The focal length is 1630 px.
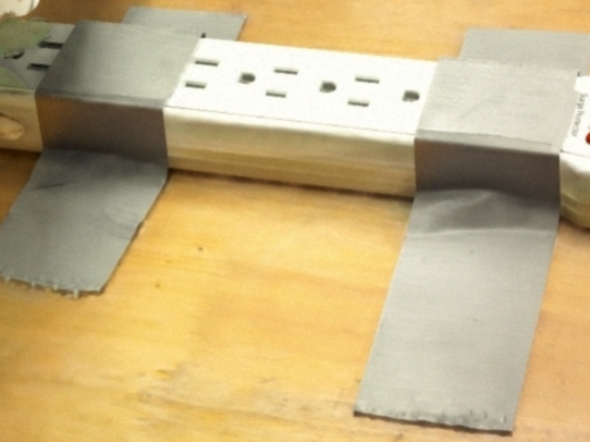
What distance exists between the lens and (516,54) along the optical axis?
0.59 meters

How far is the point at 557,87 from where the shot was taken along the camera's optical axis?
0.53 meters

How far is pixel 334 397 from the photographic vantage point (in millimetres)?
482

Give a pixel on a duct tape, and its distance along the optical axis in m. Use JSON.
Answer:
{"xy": [500, 195], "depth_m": 0.525}

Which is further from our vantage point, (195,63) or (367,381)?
(195,63)

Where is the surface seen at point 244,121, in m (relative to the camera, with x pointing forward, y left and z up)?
(0.537, 0.017, 0.033)

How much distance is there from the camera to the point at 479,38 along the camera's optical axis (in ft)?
1.97

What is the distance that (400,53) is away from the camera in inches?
23.58

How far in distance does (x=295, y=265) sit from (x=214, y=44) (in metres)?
0.09

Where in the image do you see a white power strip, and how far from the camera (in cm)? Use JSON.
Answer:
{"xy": [263, 123], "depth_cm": 53.5}

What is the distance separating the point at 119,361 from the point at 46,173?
0.09 metres

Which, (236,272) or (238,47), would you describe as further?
(238,47)

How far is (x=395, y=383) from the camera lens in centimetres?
48.2

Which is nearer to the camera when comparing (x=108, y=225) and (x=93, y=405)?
(x=93, y=405)

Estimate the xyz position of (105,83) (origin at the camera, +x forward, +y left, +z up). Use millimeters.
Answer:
(553, 65, 47)

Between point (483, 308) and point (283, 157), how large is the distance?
0.09m

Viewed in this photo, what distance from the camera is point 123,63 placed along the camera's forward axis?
56.0 cm

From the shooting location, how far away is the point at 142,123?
54.8cm

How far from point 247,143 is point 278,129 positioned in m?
0.01
